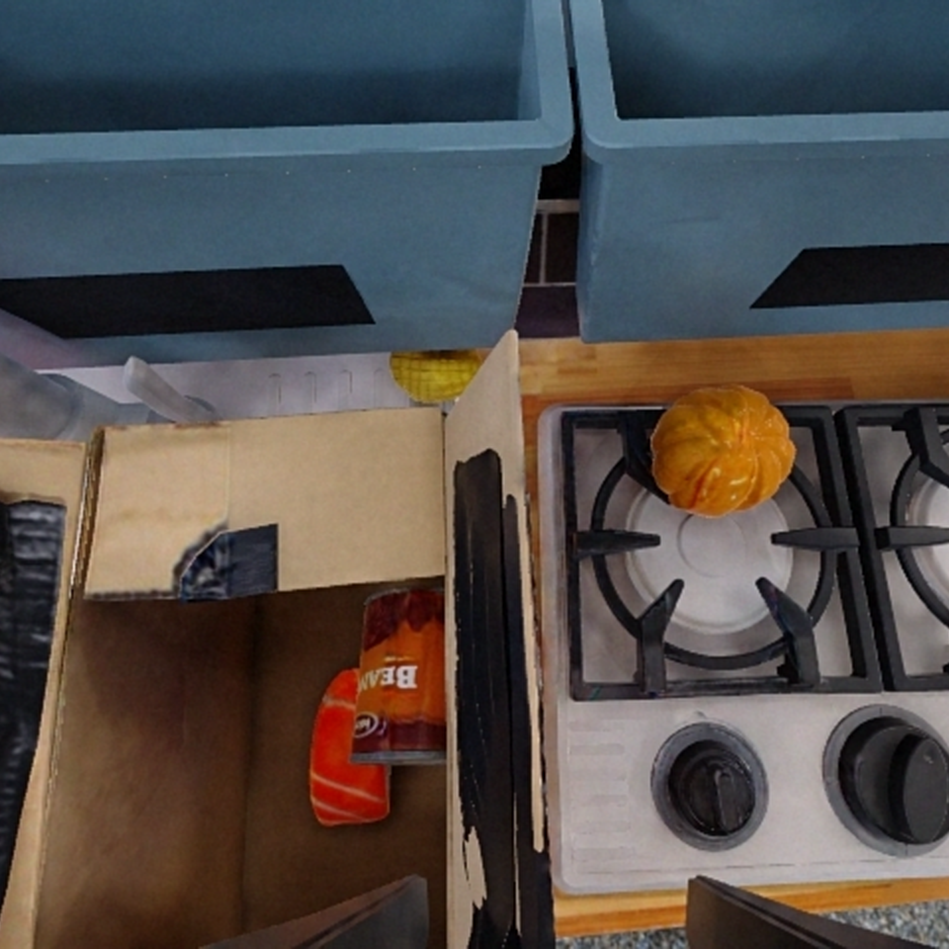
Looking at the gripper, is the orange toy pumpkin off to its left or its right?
right
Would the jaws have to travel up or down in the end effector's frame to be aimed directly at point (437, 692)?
down
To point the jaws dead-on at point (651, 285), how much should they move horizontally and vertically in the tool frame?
right by 37 mm and up by 116 mm
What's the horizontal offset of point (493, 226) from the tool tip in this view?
left by 17 mm
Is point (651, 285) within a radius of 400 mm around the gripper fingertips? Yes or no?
yes
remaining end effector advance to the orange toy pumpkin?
150 mm
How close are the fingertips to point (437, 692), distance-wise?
123 mm
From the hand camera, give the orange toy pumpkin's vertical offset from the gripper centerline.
up by 63 mm
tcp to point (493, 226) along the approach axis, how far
98 mm
